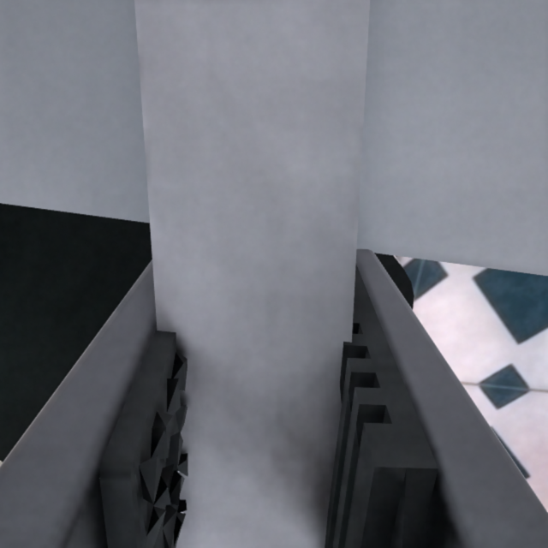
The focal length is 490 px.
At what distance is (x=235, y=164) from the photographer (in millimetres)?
41

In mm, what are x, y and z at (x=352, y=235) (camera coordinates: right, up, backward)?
(7, 3, -41)

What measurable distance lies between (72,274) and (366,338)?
0.541 m

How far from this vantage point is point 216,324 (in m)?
0.045

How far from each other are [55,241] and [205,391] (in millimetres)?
525

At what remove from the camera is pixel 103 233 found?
0.517 meters

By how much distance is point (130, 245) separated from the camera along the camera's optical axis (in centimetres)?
52.2

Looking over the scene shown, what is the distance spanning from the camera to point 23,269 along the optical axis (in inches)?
20.97

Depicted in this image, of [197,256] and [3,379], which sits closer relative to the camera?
[197,256]

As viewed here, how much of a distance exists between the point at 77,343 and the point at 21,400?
0.375ft

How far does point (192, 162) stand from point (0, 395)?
0.667m

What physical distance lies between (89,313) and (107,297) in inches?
1.21

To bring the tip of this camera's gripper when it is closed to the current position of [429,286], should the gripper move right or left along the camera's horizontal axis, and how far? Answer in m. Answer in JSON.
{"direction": "right", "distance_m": 0.189}

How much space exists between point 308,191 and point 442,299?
602 mm

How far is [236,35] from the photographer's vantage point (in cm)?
3.8

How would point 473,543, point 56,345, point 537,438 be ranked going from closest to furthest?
point 473,543 → point 56,345 → point 537,438

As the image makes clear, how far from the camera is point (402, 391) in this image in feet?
0.124

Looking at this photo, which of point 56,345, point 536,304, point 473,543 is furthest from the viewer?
point 536,304

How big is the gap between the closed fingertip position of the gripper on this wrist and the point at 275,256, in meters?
0.029

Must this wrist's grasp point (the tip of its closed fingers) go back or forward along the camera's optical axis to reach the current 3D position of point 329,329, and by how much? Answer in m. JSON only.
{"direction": "back", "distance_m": 0.026}

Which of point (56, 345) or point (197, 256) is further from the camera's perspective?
point (56, 345)

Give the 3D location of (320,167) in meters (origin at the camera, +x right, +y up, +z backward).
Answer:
(0.004, 0.009, -0.040)

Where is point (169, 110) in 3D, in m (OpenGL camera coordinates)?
(-0.008, 0.013, -0.040)

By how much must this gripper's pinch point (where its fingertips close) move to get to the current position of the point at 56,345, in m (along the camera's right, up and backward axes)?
(-0.251, -0.076, -0.502)

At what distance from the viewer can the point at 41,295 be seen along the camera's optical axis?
0.546m

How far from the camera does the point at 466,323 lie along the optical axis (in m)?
0.620

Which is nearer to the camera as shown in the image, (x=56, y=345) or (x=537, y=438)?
(x=56, y=345)
